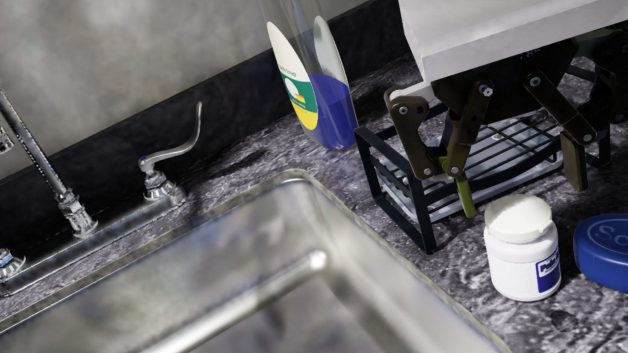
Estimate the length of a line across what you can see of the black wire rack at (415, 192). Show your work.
Actual size ≈ 11.3 cm
Opposite edges: (354, 129), (441, 218)
Size in pixels = √((441 - 354)² + (218 - 129)²) = 124 px
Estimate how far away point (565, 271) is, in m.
0.417
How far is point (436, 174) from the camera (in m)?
0.367
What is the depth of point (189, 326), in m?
0.709
